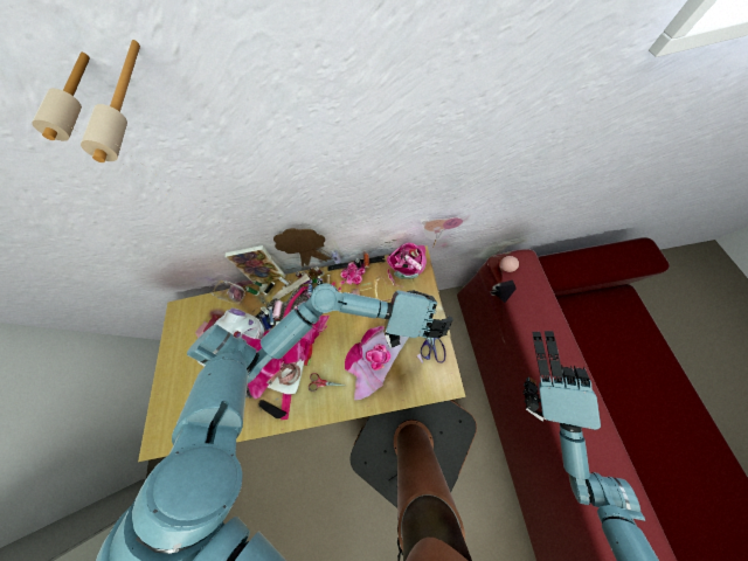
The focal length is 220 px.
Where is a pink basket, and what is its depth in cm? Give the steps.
Location: (399, 269)
Edges: (387, 261), (426, 261)
Size in the image = 426 − 387 = 39 px
Physical size ≈ 13.3 cm
Distance = focal length × physical size / size in the image = 220 × 13.3 / 39 = 75.0 cm
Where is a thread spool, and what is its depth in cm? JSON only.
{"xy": [110, 139], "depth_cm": 22.5}
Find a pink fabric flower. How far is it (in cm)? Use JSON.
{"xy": [371, 355], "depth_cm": 72.8}
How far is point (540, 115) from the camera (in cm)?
47.6
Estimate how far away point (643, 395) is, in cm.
92.7
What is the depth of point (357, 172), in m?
0.537
